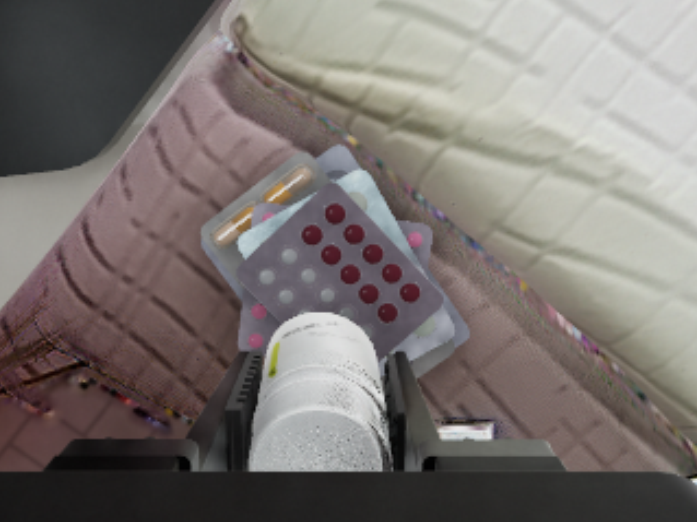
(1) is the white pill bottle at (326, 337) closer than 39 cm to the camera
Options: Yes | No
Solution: Yes
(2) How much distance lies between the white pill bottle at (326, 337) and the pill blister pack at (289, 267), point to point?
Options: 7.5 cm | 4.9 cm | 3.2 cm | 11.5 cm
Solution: 4.9 cm
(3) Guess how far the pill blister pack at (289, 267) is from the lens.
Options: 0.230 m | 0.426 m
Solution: 0.230 m
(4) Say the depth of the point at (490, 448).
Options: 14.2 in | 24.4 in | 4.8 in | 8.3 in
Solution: 4.8 in
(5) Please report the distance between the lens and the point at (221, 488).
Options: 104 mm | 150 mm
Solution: 104 mm
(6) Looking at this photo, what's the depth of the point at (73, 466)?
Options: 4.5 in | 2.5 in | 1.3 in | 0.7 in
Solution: 4.5 in
